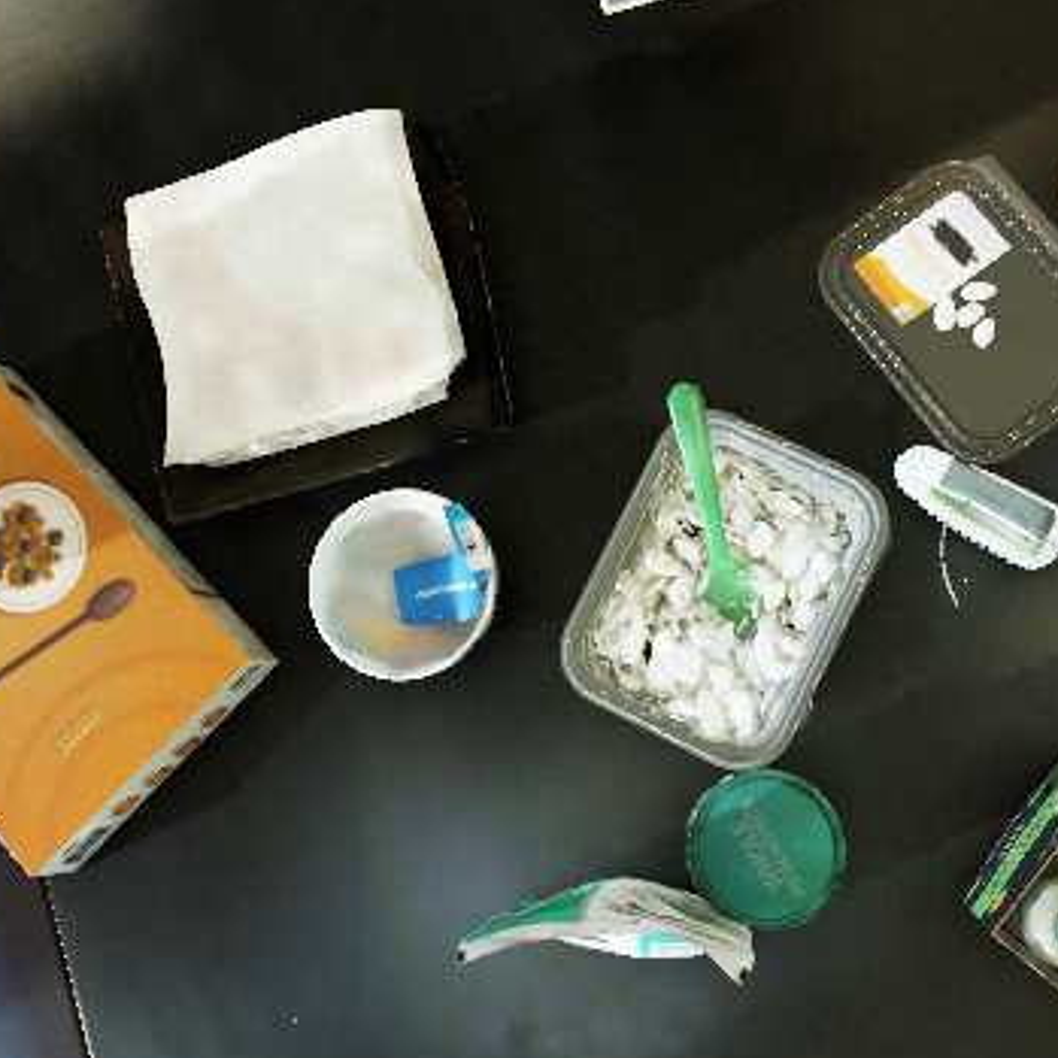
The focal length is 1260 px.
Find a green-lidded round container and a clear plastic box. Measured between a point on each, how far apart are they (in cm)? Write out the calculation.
Green-lidded round container: at (756, 865), depth ≈ 69.9 cm
Clear plastic box: at (792, 713), depth ≈ 70.7 cm
Difference across the image ≈ 8.6 cm
Depth difference = 70.7 − 69.9 = 0.8 cm
Straight-line distance = √(difference across the image² + depth difference²) = √(8.6² + 0.8²) = 8.6 cm
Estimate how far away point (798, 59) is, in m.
0.83
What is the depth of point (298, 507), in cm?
83.8
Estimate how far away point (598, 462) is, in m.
0.81
